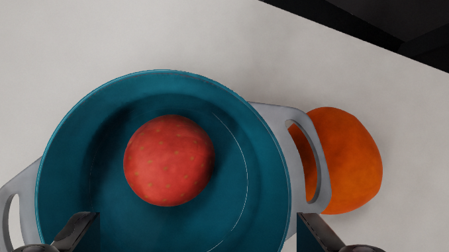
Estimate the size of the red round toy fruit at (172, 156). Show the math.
Real span ~ 5.0 cm
Edge pixels: (136, 193), (201, 128)
Apparent span = sqrt((201 - 136)**2 + (193 - 128)**2) = 92 px
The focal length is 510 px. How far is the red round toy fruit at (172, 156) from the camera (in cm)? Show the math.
Depth = focal length * real span / apparent span = 510 * 5.0 / 92 = 27.7 cm
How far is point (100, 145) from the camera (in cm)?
30.4
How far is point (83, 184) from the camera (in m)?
0.299
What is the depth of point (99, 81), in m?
0.308
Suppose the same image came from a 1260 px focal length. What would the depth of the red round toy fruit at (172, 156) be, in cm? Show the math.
Depth = focal length * real span / apparent span = 1260 * 5.0 / 92 = 68.5 cm
